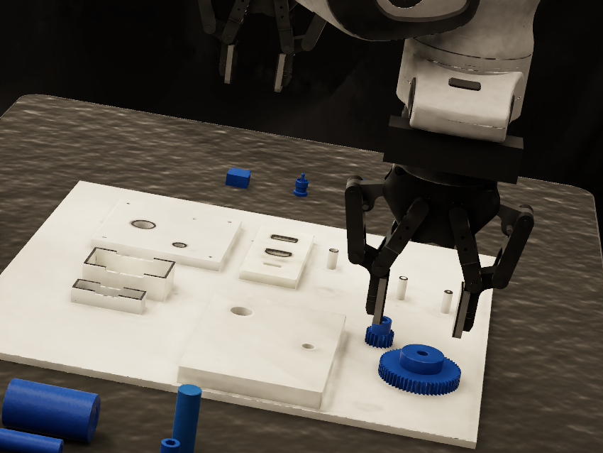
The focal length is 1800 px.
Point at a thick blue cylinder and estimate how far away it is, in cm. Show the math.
Location: (74, 410)
Edges: (3, 401), (98, 419)
Size in the image = sqrt((98 - 3)**2 + (419 - 401)**2) = 97 px
True size ~ 6.3 cm
Depth = focal length * true size / size in the image = 1800 * 6.3 / 97 = 116.9 cm
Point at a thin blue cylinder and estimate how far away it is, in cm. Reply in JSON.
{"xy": [25, 446], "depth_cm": 114.8}
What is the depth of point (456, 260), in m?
1.596
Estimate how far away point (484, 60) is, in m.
1.201
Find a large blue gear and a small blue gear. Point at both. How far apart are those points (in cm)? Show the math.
Large blue gear: pixel (430, 366), depth ~ 132.9 cm
Small blue gear: pixel (383, 339), depth ~ 138.6 cm
Offset across the image ~ 3.8 cm
Depth offset = 138.6 - 132.9 = 5.7 cm
Total distance = sqrt(offset across the image**2 + depth offset**2) = sqrt(3.8**2 + 5.7**2) = 6.9 cm
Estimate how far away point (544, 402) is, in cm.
135.7
